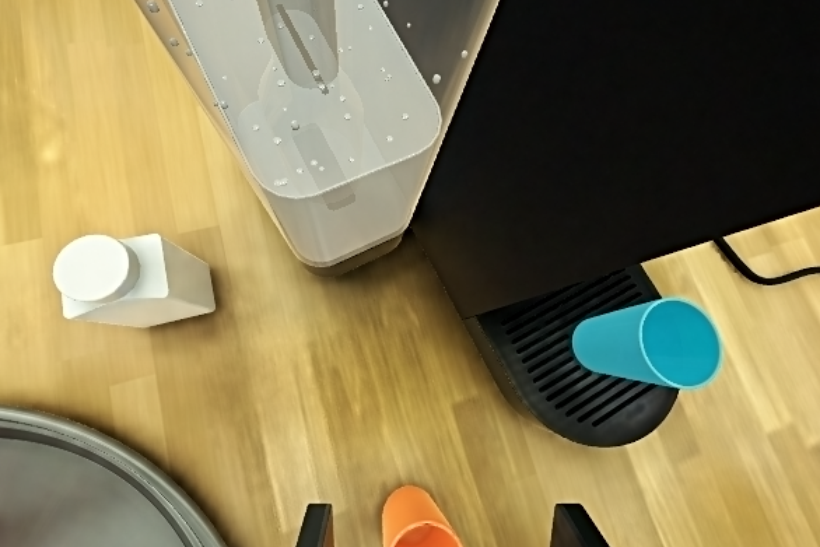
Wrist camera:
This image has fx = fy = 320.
- What's the camera depth reading for the white small bottle seen at (163, 301)? Round it.
- approximately 16 cm
- What's the depth of the blue cup seen at (630, 333) in this frame? Round it.
- approximately 15 cm
- To grasp the blue cup seen at (630, 333), what opening width is needed? Round it.
- approximately 4 cm
